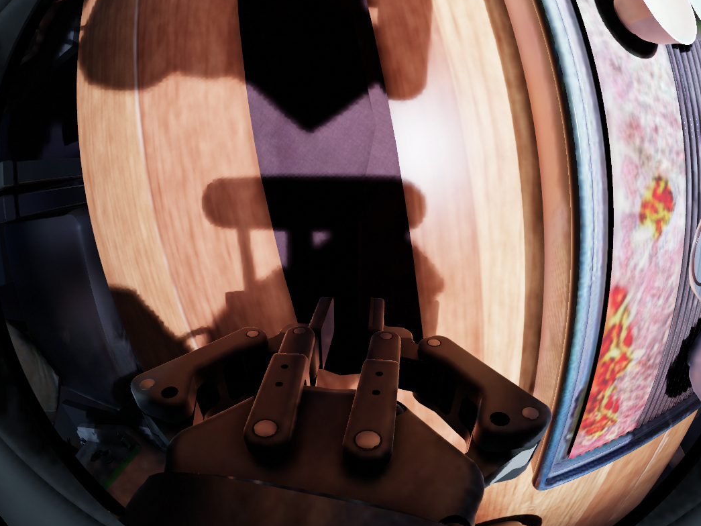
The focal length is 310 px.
distance pixel column 138, row 253 and the white lidded cup near column 695, row 361
[millimetres]
447 millimeters
How far off is pixel column 481, row 49 from pixel column 80, row 131? [millimetres]
309 millimeters
How far into the scene is the white lidded cup near column 695, row 361, counting from the camera? [millimetres]
127 millimeters
Determine the distance from pixel column 434, row 204 to pixel column 599, row 84. [millimetres]
119 millimeters
Check: pixel column 402, row 0 nearer than 260 millimeters to camera?
yes
So how far away from us is pixel column 599, row 84 in this picture? [millimetres]
103 millimeters
